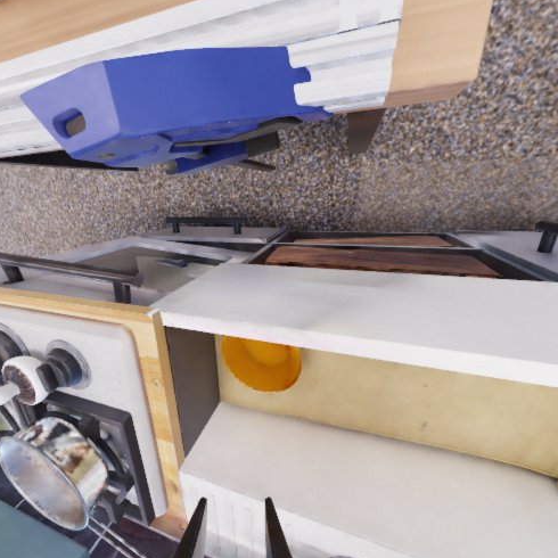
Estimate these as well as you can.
Q: Compute the depth of the spot at pixel (428, 522) in camera coordinates. Measure in centimetres. Answer in JSON.
A: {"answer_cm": 21.4}
Q: camera to the spot at pixel (37, 378) distance pls
Measure in centimetres. Answer in JSON.
A: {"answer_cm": 19.3}
Q: Please tell me the depth of the spot at pixel (112, 384) as seen from the camera. Measure in centimetres. Answer in JSON.
A: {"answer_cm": 19.7}
Q: Is the spot at pixel (438, 403) more distant from the camera than 40 cm? Answer in JSON.
A: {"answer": false}
Q: depth check: the spot at pixel (378, 326) beyond the spot at pixel (216, 511)? Answer in JSON.
A: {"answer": false}
Q: Guess how far the spot at pixel (152, 452) is from the lens. Measure in centimetres. Answer in JSON.
A: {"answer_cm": 22.1}
Q: Estimate the true distance between the spot at pixel (378, 326) and the spot at pixel (438, 403). Measure in centimetres. Answer in JSON.
A: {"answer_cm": 14.0}
